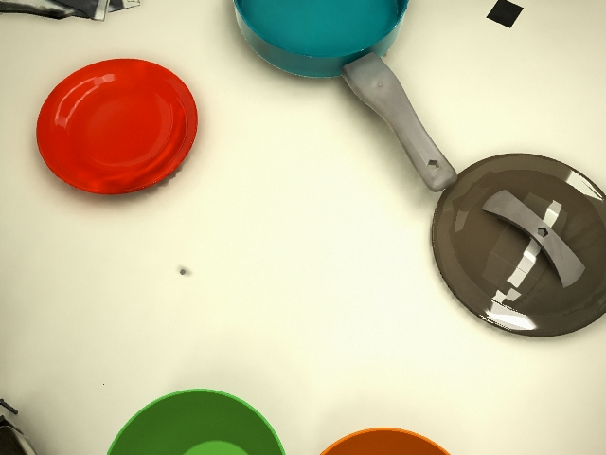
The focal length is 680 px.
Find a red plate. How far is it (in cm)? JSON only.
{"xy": [97, 132], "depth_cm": 41.6}
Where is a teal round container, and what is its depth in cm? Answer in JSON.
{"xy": [347, 36], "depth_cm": 44.7}
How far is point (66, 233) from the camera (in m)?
0.397
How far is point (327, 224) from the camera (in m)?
0.401
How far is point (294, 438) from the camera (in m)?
0.357
